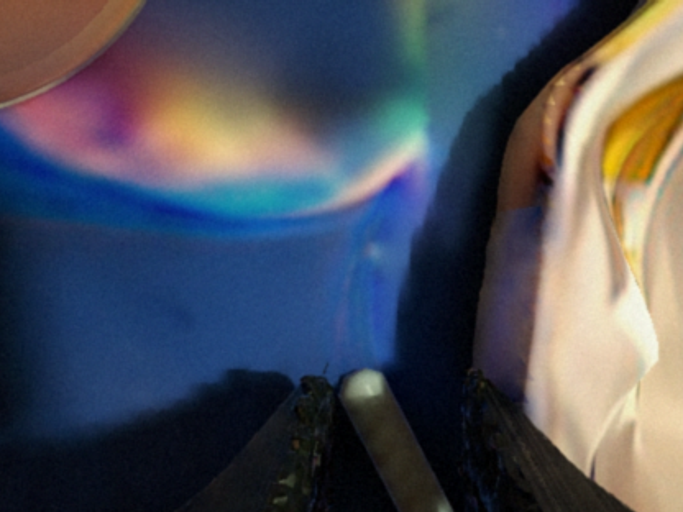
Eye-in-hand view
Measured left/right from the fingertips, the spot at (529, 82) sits 2.8 centimetres to the right.
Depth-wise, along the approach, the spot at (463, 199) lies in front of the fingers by 3.3 centimetres.
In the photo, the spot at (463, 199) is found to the right of the gripper.
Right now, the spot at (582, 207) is 4.6 centimetres from the gripper tips.
